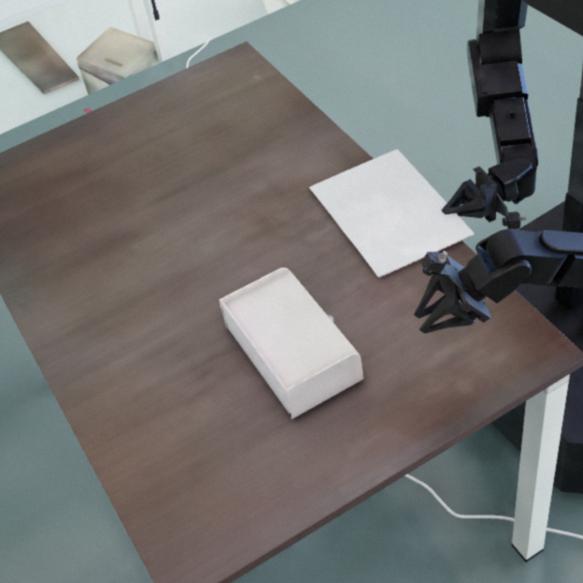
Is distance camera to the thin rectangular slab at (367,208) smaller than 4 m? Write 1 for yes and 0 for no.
1
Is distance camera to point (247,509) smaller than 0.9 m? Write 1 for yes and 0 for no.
0
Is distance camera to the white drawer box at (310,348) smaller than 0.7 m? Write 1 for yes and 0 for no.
0
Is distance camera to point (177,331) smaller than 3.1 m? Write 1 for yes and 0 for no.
1
